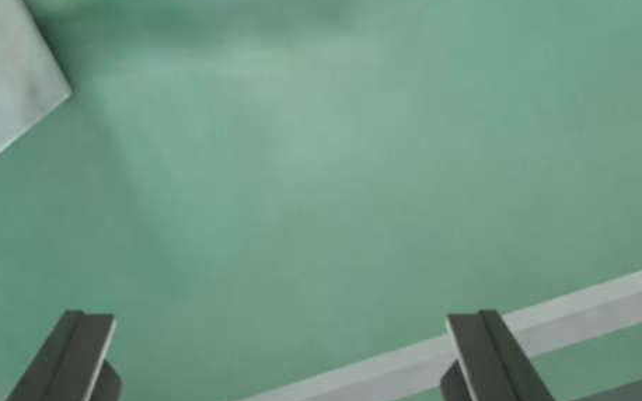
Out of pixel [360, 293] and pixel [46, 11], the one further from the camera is pixel [360, 293].
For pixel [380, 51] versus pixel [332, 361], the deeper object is pixel [332, 361].
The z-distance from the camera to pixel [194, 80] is 40.5 in.
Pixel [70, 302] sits 44.9 in from the camera.
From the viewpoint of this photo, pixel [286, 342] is 46.5 in away.
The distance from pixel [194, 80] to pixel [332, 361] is 18.3 in.
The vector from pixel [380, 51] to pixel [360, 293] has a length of 13.7 in.
